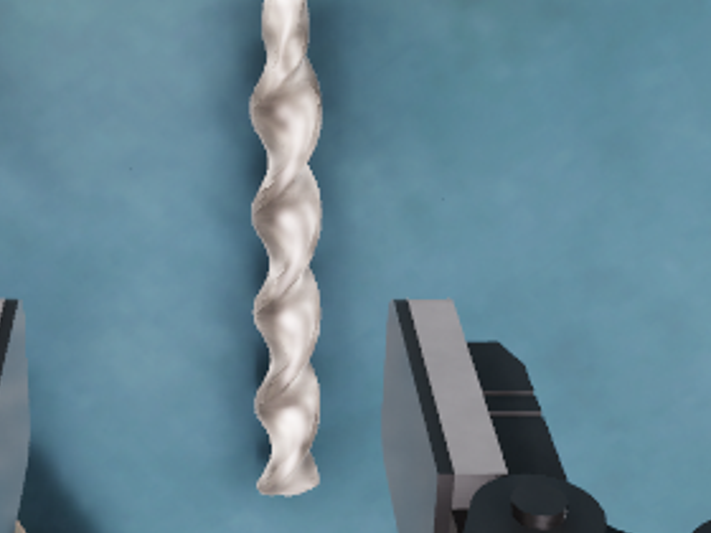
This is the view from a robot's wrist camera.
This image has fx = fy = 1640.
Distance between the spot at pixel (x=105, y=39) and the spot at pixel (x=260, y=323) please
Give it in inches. approx. 1.8 inches
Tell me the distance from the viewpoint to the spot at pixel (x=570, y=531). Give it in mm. approx. 148 millimetres
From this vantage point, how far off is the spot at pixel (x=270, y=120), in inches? approx. 8.4 inches
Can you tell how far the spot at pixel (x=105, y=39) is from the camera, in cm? approx. 21.4 centimetres
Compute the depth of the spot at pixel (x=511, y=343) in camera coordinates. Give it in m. approx. 0.242 metres
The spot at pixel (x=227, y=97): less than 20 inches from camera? yep
